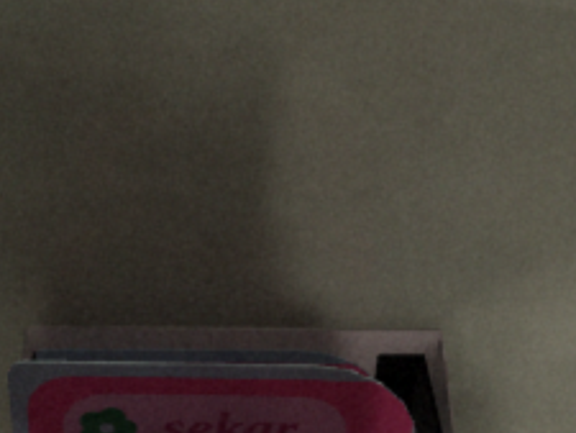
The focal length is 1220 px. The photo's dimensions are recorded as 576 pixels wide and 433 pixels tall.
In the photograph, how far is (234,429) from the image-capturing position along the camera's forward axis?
221mm

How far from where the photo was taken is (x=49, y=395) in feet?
0.70

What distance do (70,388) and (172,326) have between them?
1.30 inches

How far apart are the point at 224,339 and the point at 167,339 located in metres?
0.01

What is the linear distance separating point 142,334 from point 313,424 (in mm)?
41

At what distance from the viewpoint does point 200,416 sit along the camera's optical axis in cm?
21.8

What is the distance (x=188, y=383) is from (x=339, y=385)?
0.03 metres

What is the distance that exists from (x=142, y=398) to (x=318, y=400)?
31mm

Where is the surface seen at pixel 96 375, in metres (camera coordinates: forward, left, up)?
(0.211, 0.034, -0.028)

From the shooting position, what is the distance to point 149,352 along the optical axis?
242 mm

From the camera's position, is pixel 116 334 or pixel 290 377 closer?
pixel 290 377

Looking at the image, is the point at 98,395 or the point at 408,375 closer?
the point at 98,395

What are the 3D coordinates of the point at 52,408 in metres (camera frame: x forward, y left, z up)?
(0.215, 0.042, -0.034)

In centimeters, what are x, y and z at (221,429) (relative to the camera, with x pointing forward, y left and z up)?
(22.0, 1.2, -3.9)

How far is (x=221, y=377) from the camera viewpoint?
0.700 feet

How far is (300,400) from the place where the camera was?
8.56 inches

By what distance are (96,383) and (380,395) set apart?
0.05 meters

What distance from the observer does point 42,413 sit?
21.6cm

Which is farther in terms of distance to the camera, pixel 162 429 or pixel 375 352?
pixel 375 352

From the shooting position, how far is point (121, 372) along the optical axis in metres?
0.21

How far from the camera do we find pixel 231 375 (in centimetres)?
21.3
